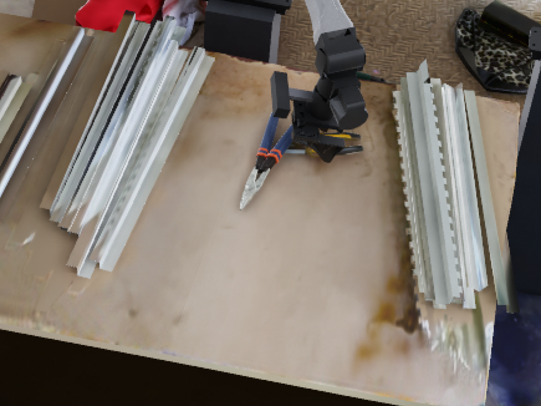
For this image, is the surface at <142, 165> less than 6 meters away from the camera? Yes or no?
Answer:
yes
For this image, is the camera closer to the surface at <499, 21> or not, when compared with the surface at <443, 189>? Yes or no?
Answer:
no
Please estimate how far the surface at <50, 199> lies from the surface at <124, 25>. Report lengths in metres. Digits only.
Answer:
0.47
So how far away from us is the surface at <50, 199> in this picture? Report lengths in metres. Digits only.
Answer:
2.99
From the camera, how far is the surface at <124, 25>? Report lengths in metres. Digits only.
Answer:
3.29
